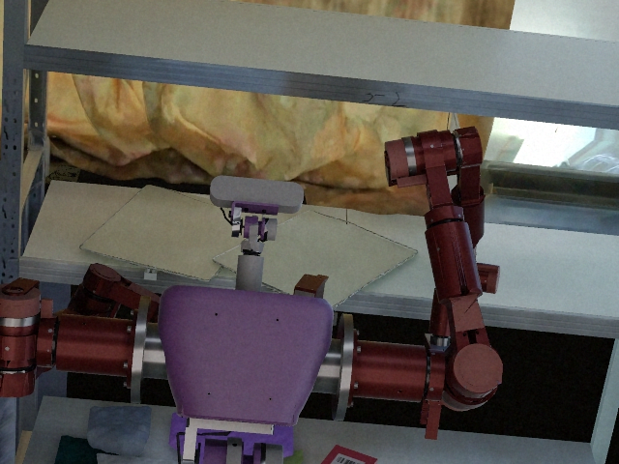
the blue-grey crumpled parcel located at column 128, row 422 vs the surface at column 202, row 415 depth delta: 1.21 m
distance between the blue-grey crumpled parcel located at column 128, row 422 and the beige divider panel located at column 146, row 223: 0.54 m
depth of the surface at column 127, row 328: 2.42 m
